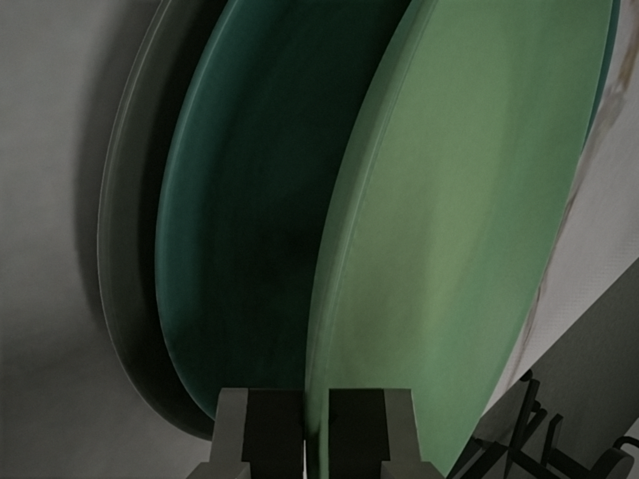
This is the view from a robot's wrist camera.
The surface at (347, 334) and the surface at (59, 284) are 2.6 inches apart.
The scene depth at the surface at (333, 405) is 4.8 inches.
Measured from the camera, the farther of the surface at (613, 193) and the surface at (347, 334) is the surface at (613, 193).
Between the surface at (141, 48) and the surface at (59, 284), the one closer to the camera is the surface at (141, 48).
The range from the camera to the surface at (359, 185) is 4.2 inches.
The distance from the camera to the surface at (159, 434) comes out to 8.4 inches.
